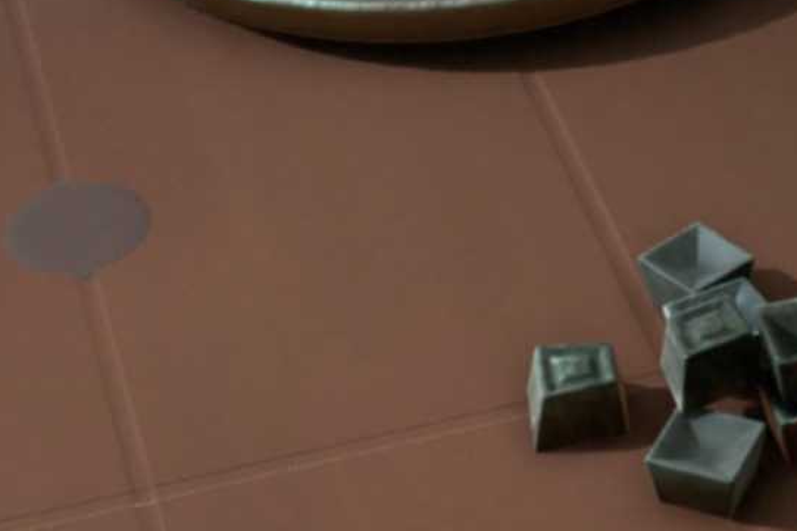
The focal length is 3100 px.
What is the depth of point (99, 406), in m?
0.859
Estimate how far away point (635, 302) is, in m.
0.877
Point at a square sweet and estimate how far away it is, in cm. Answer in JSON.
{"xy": [794, 353], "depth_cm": 81.0}
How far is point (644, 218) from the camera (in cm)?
90.5
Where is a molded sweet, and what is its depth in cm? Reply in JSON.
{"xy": [685, 275], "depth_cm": 86.5}
